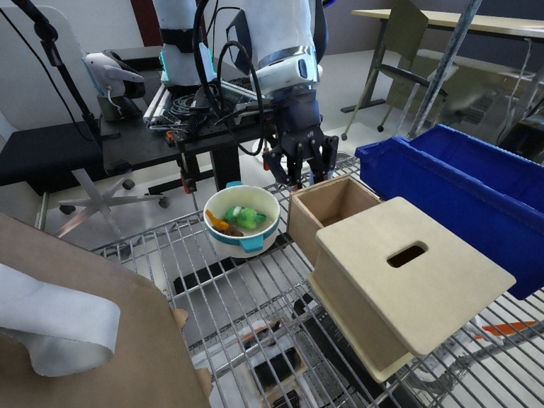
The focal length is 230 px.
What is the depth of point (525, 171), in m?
0.363
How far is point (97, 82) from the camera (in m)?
0.580
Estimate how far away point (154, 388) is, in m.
0.208
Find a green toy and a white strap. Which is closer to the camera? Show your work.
Green toy: pixel (243, 214), depth: about 40.7 cm
White strap: pixel (88, 327), depth: about 14.5 cm
Comparison: 14.5 < 40.7
Answer: white strap
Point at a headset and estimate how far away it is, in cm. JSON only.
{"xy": [125, 78], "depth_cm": 57.8}
